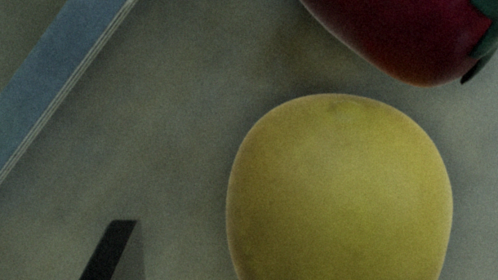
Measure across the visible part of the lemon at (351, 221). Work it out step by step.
Physical size ≈ 5.1 cm
Opposite edges: (226, 221), (452, 221)
Size in pixels = 452 − 226 = 226 px
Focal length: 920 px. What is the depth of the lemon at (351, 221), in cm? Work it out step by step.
Distance = focal length × physical size ÷ size in pixels = 920 × 5.1 ÷ 226 = 20.8 cm
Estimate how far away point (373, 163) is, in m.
0.196
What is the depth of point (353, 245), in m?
0.194
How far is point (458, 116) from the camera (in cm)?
24.2
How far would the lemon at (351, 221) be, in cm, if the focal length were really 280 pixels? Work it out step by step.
Distance = focal length × physical size ÷ size in pixels = 280 × 5.1 ÷ 226 = 6.3 cm
